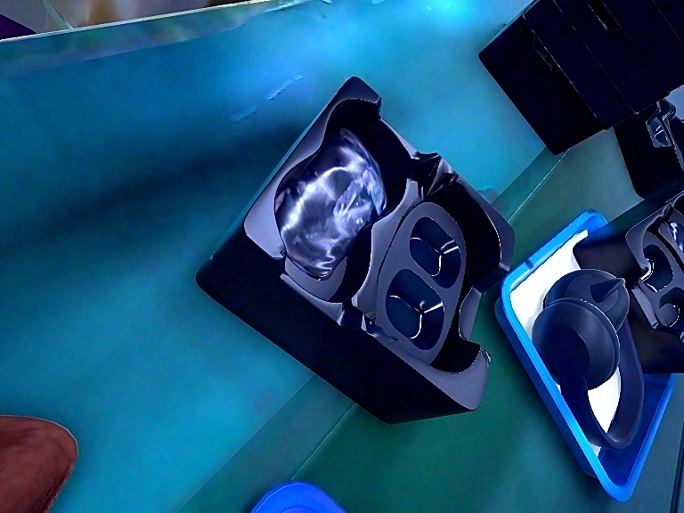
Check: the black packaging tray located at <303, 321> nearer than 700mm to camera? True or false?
True
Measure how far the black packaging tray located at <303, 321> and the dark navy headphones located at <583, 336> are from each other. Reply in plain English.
That's roughly 307mm.
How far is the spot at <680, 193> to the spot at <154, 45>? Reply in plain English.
Looks like 675mm.
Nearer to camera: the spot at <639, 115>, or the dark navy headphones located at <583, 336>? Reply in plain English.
That's the dark navy headphones located at <583, 336>.
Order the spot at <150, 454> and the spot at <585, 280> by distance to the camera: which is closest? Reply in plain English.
That's the spot at <150, 454>.
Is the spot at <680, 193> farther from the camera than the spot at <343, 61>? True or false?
True
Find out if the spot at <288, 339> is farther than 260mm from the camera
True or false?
True
